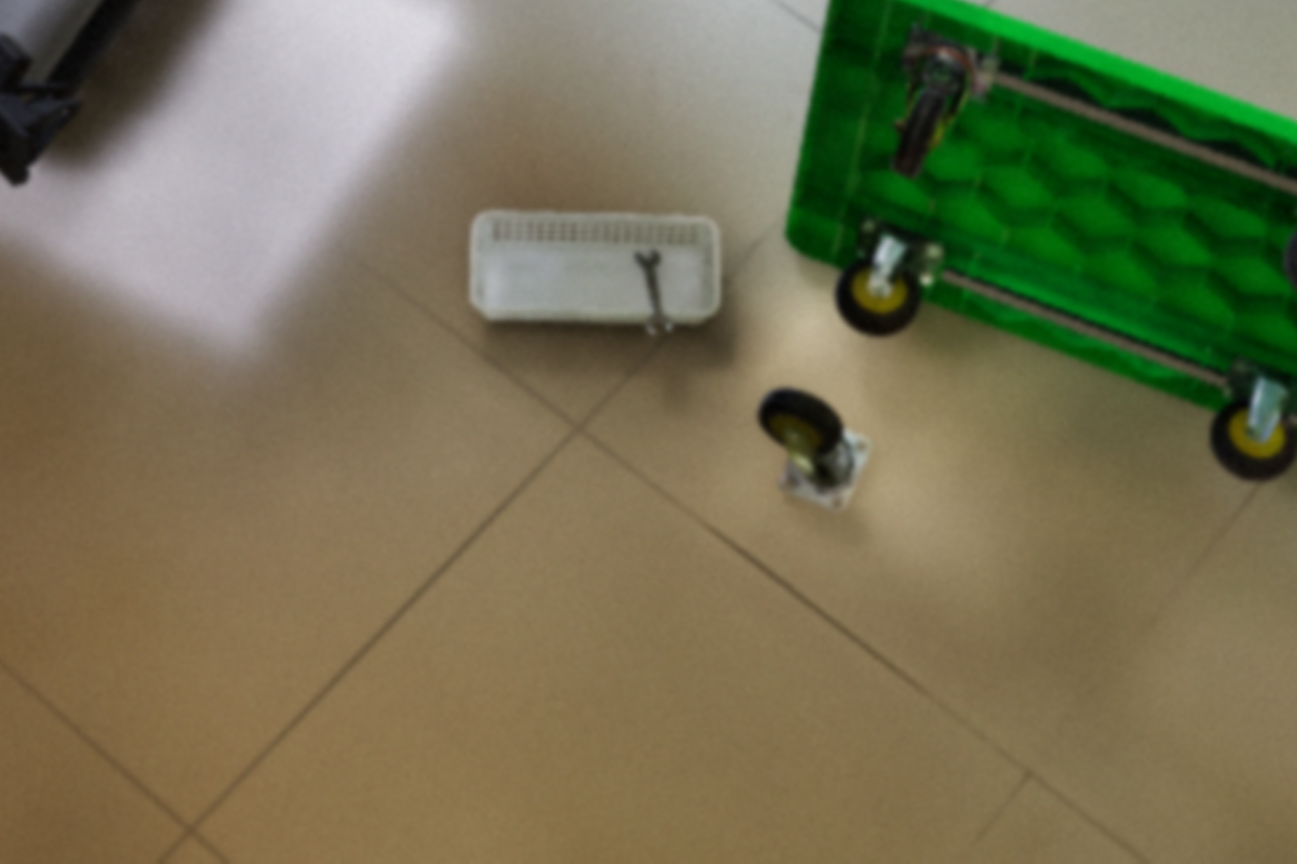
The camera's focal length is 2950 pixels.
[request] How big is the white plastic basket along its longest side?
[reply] 0.28 m
